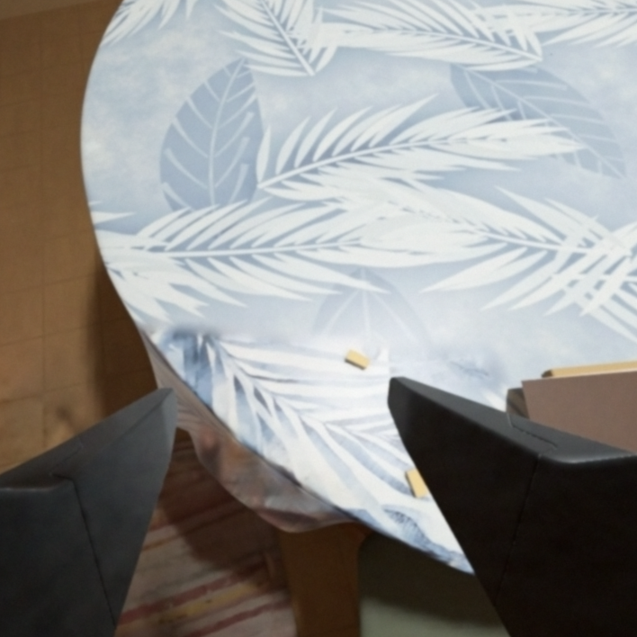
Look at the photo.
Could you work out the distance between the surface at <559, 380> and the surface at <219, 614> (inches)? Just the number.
39
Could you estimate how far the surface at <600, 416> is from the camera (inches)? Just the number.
10
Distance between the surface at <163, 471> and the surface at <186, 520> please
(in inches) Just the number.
39
